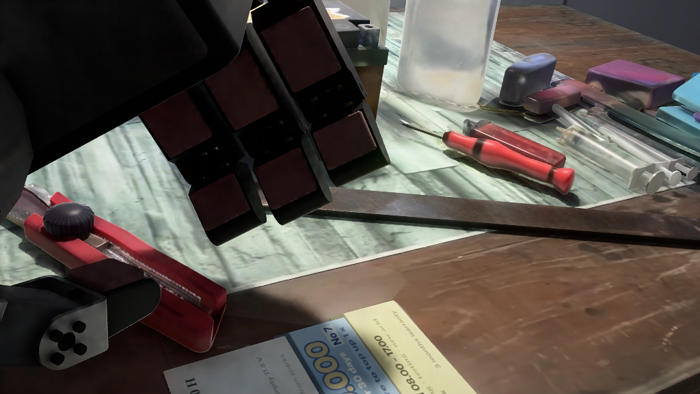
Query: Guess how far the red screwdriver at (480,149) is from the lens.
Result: 16.8 in
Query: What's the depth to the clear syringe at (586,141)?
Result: 18.1 in
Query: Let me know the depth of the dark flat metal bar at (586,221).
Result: 14.8 in
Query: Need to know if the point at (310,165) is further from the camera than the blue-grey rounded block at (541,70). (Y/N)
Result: N
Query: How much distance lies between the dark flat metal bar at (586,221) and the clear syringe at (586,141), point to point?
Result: 4.2 in
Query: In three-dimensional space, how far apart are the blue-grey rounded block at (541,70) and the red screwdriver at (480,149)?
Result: 7.2 in
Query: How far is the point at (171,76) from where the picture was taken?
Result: 3.7 in
